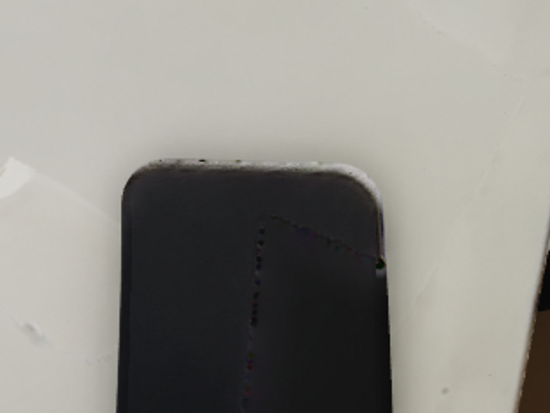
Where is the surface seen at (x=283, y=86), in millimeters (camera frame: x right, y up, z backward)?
(2, 36, -181)

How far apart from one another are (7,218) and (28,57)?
0.171 feet

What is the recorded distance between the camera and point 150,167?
0.158 metres

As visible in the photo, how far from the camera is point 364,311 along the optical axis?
0.488 ft

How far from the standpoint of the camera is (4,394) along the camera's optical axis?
0.150 metres

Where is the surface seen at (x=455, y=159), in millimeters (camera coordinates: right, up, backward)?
(55, 13, -177)

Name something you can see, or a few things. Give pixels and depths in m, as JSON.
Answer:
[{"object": "black phone case", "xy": [218, 303], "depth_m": 0.148}]

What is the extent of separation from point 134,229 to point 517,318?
113 mm

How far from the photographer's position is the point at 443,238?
169mm

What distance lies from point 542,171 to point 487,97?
0.028 m

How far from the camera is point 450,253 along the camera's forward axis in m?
0.168

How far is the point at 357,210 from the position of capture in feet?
0.516

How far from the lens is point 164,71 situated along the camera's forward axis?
181 millimetres

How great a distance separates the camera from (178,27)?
0.186 meters

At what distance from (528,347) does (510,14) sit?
10.5 cm
